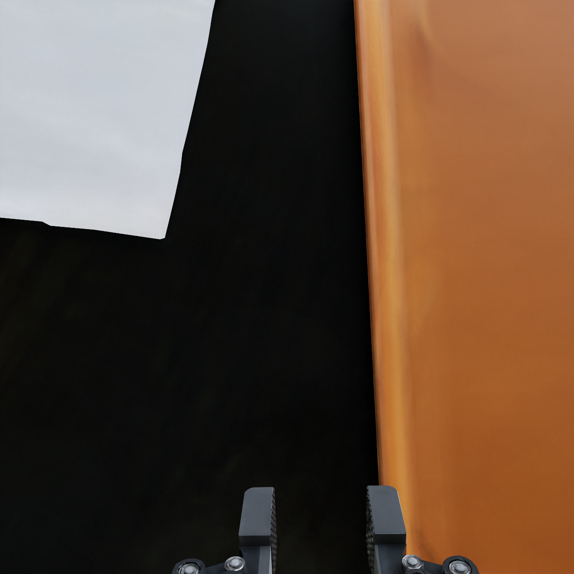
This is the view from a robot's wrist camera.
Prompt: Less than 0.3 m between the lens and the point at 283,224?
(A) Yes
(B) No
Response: A

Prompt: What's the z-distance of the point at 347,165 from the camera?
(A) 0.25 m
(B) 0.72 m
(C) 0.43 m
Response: A

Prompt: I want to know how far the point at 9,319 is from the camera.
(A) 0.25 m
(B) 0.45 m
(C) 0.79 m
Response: A

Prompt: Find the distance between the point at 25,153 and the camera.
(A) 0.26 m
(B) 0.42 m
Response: A

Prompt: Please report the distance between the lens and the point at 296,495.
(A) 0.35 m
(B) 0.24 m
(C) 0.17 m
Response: B

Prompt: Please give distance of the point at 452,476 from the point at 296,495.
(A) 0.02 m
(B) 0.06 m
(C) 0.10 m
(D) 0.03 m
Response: B

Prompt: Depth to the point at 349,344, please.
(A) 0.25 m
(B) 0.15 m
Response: A

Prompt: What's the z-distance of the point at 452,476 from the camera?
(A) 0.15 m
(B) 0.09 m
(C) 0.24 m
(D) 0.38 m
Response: C

